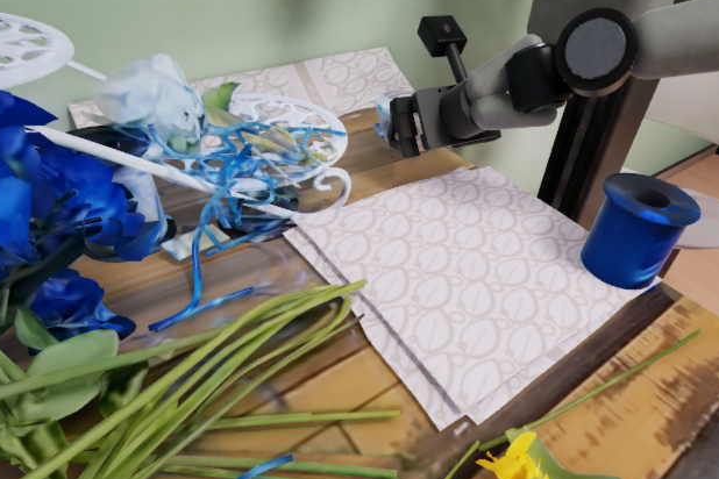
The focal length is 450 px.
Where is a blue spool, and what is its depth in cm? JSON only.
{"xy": [649, 237], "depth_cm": 40.6}
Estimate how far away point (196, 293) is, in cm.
39.2
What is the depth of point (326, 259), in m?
0.446
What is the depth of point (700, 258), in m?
1.680
